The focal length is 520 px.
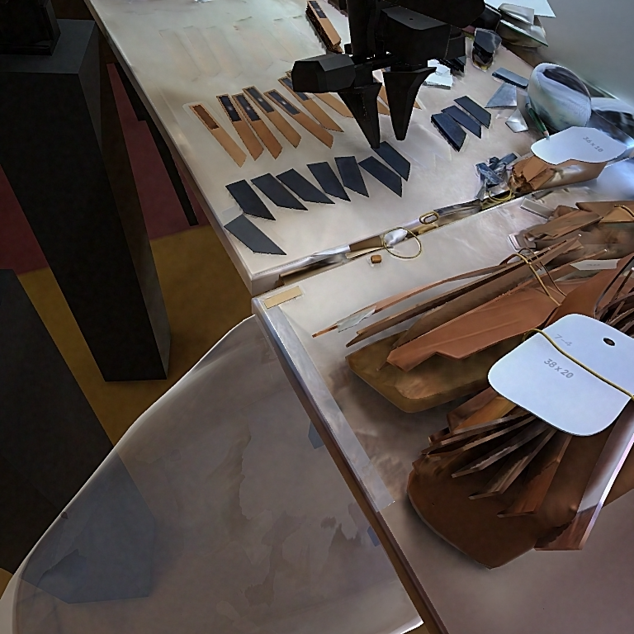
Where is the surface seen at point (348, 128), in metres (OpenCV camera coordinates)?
(0.037, -0.222, 0.615)

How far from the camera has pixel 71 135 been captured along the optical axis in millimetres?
706

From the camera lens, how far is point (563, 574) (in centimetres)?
33.7

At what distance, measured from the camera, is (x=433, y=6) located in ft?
0.63

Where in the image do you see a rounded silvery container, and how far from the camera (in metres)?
[559,92], 0.603 metres

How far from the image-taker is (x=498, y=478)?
0.924ft

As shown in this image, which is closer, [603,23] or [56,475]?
[56,475]

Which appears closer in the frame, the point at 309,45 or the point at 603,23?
the point at 309,45

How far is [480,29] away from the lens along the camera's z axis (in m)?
0.76

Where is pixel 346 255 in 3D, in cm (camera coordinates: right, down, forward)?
(2.8, -5.8, 49.2)

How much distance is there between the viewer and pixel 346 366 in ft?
1.37

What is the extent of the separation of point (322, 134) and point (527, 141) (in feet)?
0.81

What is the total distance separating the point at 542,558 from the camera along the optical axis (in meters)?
0.34

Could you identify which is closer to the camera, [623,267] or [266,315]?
[623,267]

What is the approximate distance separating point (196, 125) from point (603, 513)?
21.23 inches

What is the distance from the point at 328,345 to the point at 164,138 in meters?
0.34

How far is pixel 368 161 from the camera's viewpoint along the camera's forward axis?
57.7cm

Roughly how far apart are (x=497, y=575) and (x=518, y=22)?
755 millimetres
